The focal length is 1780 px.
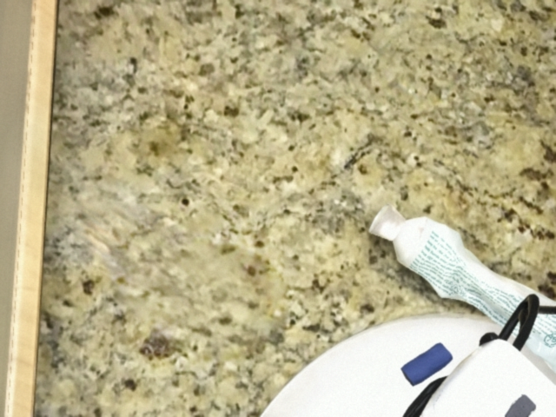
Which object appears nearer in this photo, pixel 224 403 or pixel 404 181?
pixel 224 403

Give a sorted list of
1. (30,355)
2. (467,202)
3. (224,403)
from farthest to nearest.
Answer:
(467,202) → (224,403) → (30,355)

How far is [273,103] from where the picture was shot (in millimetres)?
1237

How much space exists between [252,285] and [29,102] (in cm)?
21.5

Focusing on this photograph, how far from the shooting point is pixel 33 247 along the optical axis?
3.346ft

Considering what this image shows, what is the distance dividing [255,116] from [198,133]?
42 mm

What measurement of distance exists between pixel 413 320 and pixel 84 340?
0.223 metres

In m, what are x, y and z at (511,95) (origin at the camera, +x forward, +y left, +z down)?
(1.263, -0.166, -0.080)

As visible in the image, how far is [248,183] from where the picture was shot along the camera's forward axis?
3.967 ft

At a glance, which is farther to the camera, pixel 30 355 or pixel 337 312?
pixel 337 312

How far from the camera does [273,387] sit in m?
1.152

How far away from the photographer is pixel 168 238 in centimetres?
118.5

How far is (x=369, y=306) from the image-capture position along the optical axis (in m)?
1.184

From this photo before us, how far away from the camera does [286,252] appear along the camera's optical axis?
3.910ft

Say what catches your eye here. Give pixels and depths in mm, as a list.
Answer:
- crumpled white toothpaste tube [462, 277]: 1170 mm

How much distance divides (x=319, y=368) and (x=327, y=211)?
0.365 ft

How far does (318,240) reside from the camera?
119.9 centimetres

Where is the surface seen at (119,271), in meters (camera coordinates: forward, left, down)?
(1.171, 0.105, 0.042)
